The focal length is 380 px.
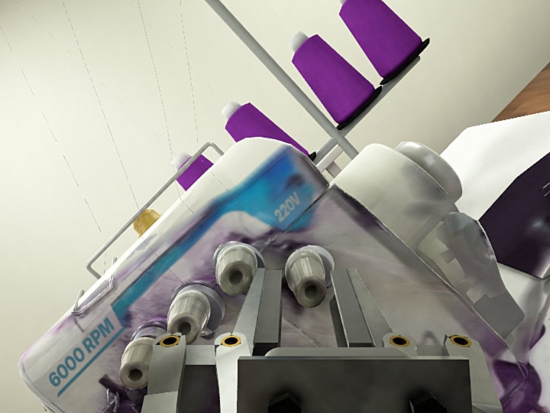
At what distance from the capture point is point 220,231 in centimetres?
22.8

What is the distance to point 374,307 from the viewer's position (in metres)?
0.14

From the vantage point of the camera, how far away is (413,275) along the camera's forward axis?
227 millimetres

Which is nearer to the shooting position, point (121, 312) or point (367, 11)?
point (121, 312)

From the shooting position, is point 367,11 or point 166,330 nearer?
point 166,330

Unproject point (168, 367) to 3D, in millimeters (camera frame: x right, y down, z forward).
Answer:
(-29, 44, 103)

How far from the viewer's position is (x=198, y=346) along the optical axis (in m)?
0.12

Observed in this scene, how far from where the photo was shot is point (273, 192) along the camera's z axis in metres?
0.23

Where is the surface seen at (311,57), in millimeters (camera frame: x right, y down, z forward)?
(48, -192, 506)

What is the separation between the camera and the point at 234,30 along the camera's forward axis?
51.4cm

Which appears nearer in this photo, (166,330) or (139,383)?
(139,383)

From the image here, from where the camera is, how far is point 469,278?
9.98 inches

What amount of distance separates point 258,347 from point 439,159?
21.9 centimetres

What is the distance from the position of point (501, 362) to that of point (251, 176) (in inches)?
7.68

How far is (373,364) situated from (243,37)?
0.53 m

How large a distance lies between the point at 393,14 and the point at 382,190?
1.159ft

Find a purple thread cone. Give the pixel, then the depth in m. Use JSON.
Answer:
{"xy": [312, 53], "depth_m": 0.505}

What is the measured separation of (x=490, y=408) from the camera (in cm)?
8.5
